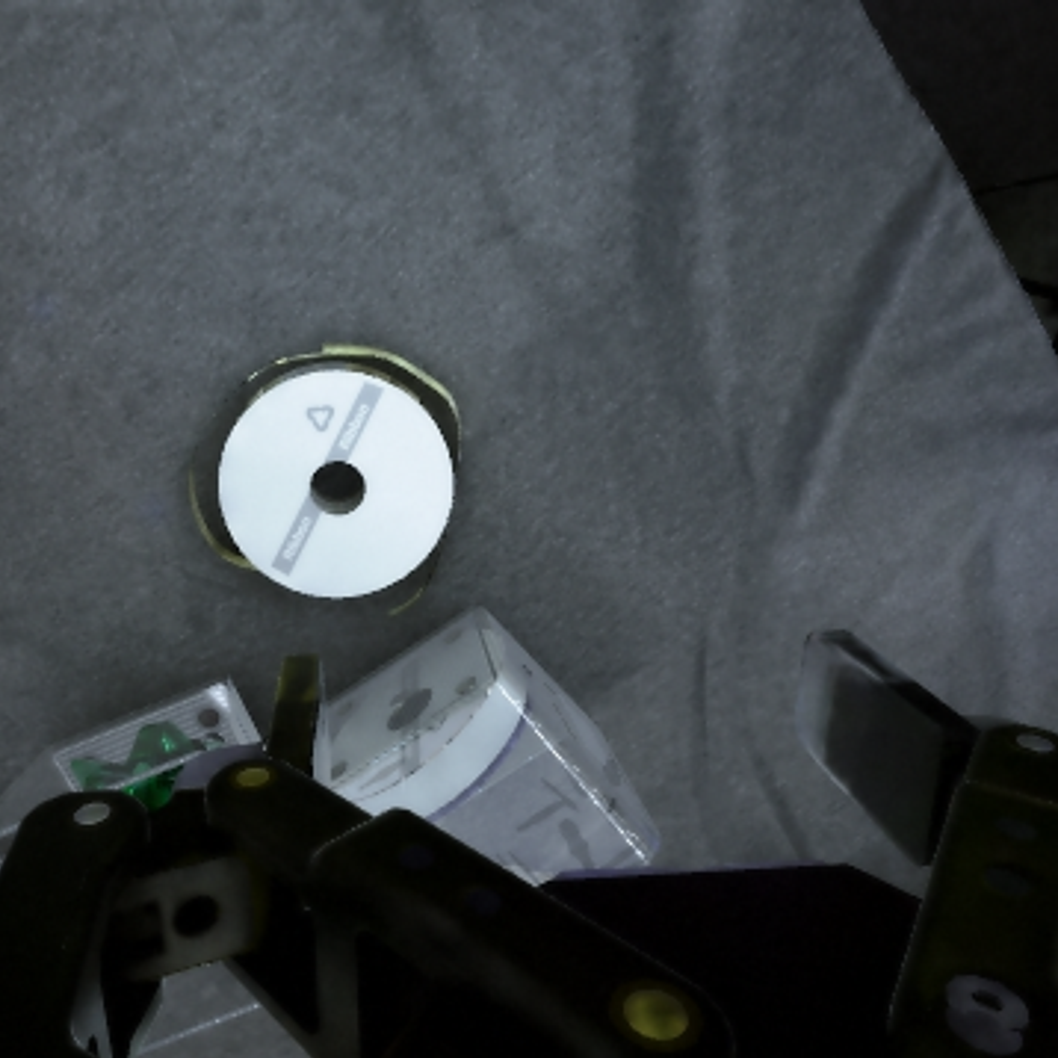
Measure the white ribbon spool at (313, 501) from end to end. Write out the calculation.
Real size ≈ 8.5 cm
Edge pixels: (248, 566), (416, 399)
Apparent size = √((416 − 248)² + (566 − 399)²) = 237 px
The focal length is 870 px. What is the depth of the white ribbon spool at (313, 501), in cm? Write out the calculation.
Depth = focal length × real size ÷ apparent size = 870 × 8.5 ÷ 237 = 31.2 cm
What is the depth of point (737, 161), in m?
0.307
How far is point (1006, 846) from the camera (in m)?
0.085
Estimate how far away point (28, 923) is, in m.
0.084
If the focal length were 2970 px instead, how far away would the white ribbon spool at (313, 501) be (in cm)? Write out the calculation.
Depth = focal length × real size ÷ apparent size = 2970 × 8.5 ÷ 237 = 106.5 cm
